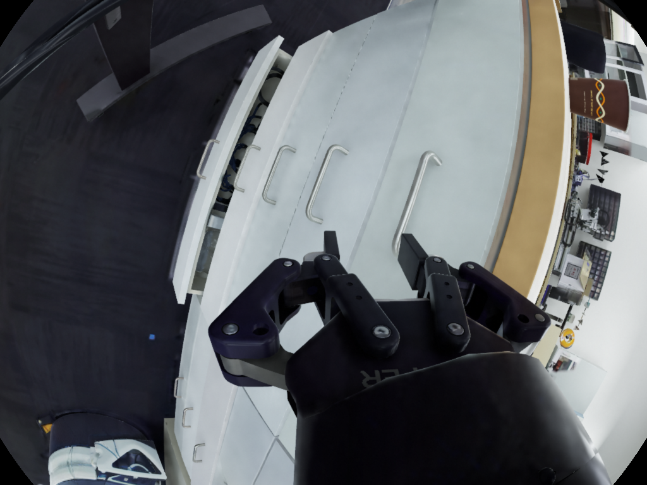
Measured from the fingertips, the drawer at [254, 249] is 342 mm away.
Counting only the direction the gripper points, the brown paper cup at [580, 105] is ahead of the jaw tips by 123 mm.
For the fingers to line up with the brown paper cup at [580, 105], the hand should shift 359 mm to the right.
For the fingers to point right at the brown paper cup at [580, 105], the wrist-cam view says move up.
In the plane perpendicular to the gripper's axis, the tool must move to align with the spot at [407, 161] by 63 mm to the right and 43 mm up.
